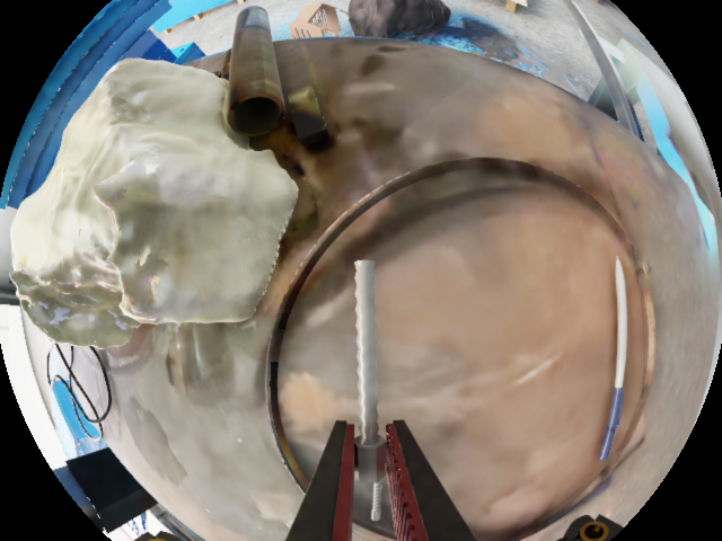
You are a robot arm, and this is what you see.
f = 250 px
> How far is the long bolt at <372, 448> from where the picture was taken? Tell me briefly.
78 mm, roughly.
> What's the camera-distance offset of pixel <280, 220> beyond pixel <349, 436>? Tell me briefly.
Around 84 mm, I think.
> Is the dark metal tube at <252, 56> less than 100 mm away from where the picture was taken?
No
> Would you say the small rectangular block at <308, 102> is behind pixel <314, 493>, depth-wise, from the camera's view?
Yes
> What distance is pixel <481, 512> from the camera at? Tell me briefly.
Roughly 105 mm.
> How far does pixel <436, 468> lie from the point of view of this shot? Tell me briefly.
It's 118 mm away.
